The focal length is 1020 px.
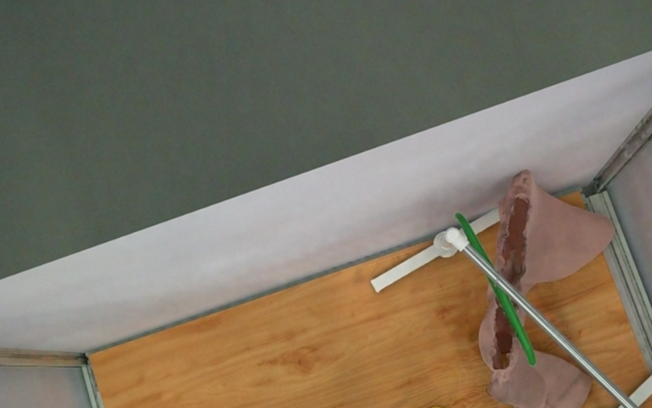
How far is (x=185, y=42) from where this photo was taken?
3147mm

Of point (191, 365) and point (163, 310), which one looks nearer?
point (163, 310)

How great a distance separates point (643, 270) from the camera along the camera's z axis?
2.176 m

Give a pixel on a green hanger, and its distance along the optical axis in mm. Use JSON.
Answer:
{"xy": [515, 324], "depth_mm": 1685}

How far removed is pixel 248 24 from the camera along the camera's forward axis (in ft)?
10.284

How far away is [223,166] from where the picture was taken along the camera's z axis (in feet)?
10.068

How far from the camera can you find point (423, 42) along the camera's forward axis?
3068 mm

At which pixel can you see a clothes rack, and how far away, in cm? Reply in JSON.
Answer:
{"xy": [650, 385], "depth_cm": 208.0}

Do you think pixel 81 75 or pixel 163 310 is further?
pixel 81 75

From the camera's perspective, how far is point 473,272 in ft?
7.165

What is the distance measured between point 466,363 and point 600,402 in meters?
0.282

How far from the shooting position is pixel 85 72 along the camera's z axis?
10.384 feet

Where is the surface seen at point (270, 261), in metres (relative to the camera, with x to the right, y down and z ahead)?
(-0.102, 0.107, 1.891)

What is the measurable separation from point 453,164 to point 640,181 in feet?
1.881

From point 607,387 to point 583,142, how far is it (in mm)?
424

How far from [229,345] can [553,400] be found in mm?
689

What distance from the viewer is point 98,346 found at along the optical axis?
2.240m

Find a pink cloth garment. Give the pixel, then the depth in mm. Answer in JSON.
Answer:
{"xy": [577, 235], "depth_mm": 2062}

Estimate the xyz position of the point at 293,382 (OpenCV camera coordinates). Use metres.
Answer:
(-0.069, 0.381, 2.185)

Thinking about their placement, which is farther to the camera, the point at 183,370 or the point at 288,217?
the point at 183,370
